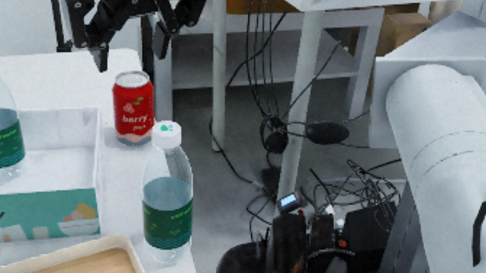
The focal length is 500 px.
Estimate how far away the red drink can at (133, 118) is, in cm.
81.3
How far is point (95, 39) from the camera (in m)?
0.465
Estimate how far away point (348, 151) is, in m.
1.756
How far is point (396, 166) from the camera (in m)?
1.697
